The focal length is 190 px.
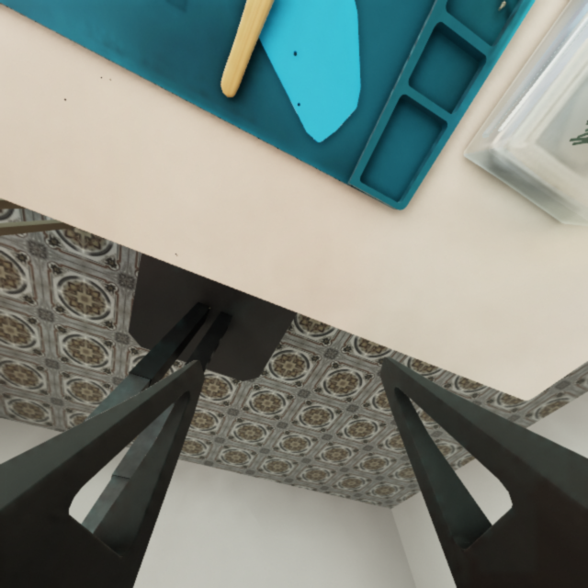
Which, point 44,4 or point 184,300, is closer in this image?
point 44,4

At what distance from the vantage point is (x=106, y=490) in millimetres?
293

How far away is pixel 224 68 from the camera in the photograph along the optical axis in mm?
118

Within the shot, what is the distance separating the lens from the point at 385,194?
148 millimetres

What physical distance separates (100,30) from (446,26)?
0.656 feet

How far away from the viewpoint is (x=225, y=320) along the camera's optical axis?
738 mm

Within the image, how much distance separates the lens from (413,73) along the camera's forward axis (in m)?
0.119

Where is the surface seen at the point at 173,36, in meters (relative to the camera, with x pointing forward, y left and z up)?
(0.112, 0.071, 0.152)

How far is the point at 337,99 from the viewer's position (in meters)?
0.123

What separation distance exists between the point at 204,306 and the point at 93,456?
760mm

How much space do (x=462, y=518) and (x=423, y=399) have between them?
38 mm

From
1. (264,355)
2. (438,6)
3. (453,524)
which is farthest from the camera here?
(264,355)

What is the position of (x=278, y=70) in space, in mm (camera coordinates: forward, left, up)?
(117, 9, 138)

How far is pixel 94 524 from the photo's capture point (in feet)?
0.871

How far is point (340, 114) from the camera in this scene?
126 mm

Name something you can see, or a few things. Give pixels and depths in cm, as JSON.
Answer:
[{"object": "light wooden brush", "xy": [245, 44], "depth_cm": 10.9}]

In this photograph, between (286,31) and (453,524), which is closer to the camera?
(453,524)

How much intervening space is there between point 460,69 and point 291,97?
10.6 centimetres
